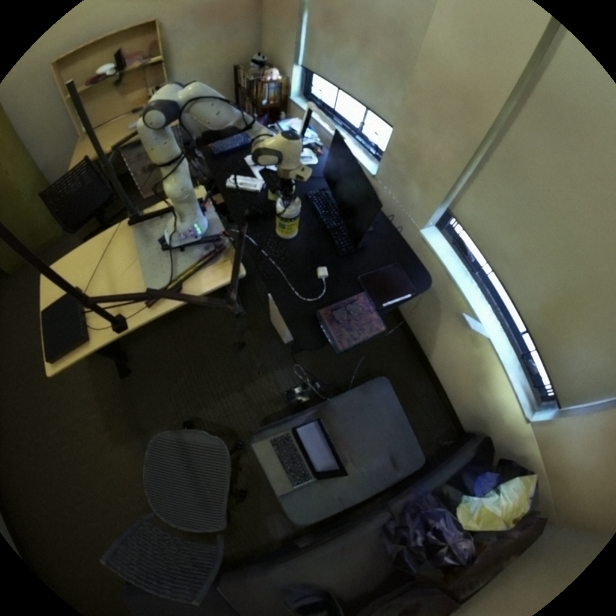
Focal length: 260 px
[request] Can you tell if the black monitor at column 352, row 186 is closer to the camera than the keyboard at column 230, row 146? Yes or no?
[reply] yes
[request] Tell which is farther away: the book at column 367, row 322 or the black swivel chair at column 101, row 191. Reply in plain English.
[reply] As for the book at column 367, row 322 and the black swivel chair at column 101, row 191, the farther away is the black swivel chair.
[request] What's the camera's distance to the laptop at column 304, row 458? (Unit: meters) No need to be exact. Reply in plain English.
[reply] The laptop at column 304, row 458 appears at a camera distance of 1.1 metres.
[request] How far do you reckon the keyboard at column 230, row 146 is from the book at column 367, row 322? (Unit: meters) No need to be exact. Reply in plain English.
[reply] Measured in 3D, the distance from the keyboard at column 230, row 146 to the book at column 367, row 322 is 1.4 metres.
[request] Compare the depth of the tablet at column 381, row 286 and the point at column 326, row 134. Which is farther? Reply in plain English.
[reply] Looking at the tablet at column 381, row 286 and the point at column 326, row 134, the one further back is the point at column 326, row 134.
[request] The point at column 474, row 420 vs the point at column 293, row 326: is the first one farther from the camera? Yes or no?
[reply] yes
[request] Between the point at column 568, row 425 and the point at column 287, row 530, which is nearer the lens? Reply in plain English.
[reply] For the point at column 287, row 530 versus the point at column 568, row 425, closer to the camera is the point at column 568, row 425.
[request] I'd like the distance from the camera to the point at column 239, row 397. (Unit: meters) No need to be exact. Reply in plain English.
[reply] Measured from the camera, the point at column 239, row 397 is 1.6 metres away.
